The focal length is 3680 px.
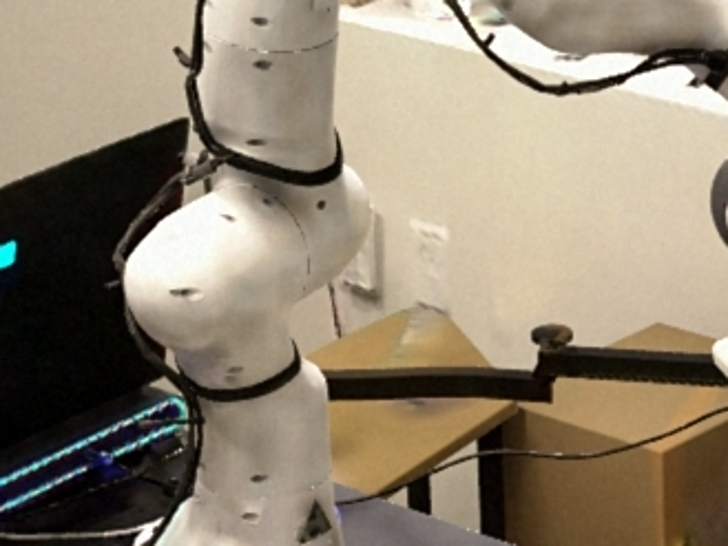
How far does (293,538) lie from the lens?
2959 millimetres

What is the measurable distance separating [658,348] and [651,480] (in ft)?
0.909

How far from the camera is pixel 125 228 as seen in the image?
11.111ft

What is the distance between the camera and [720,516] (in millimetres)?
3996

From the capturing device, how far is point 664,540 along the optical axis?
3.935m

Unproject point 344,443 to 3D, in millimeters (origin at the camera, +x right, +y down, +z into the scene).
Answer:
(-21, 181, 3899)

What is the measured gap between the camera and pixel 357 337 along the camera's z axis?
164.33 inches

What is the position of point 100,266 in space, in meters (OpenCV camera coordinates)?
(-0.242, -0.006, 3.383)

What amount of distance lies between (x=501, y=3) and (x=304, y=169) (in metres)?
0.296

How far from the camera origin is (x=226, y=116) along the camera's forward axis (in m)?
2.818

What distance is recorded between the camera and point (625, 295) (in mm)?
4275

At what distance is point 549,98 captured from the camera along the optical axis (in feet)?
13.993

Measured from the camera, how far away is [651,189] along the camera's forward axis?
165.21 inches

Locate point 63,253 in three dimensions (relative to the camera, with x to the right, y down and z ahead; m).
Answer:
(-0.272, -0.018, 3.333)
